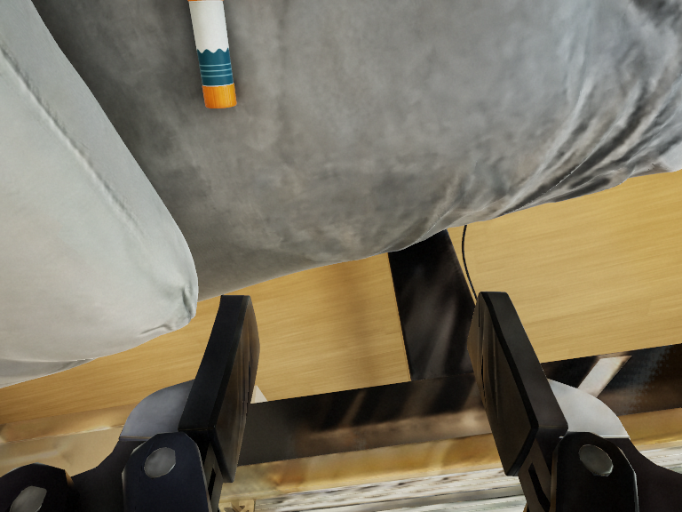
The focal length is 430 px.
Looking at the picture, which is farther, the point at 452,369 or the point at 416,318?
the point at 416,318

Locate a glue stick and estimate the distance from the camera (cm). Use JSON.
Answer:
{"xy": [210, 49], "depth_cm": 34.4}

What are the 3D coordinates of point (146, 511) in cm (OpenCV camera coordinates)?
(-2.9, 3.8, 6.5)

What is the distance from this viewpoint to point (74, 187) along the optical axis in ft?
1.00

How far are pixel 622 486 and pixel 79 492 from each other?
0.09m

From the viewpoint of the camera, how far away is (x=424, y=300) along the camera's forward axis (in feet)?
1.82

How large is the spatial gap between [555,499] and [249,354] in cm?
6.8

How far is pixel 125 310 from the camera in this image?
13.52 inches

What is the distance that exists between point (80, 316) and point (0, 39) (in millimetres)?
190

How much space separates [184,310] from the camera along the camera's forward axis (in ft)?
1.26

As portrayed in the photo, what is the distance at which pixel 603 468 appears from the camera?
69 millimetres

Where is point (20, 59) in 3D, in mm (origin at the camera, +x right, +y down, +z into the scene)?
(-208, -128, 282)

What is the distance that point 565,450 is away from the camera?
72 mm

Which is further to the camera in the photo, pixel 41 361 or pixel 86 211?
pixel 41 361

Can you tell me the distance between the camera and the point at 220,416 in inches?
3.21

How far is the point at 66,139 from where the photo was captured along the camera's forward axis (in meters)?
0.30

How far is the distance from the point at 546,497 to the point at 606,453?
0.054 ft
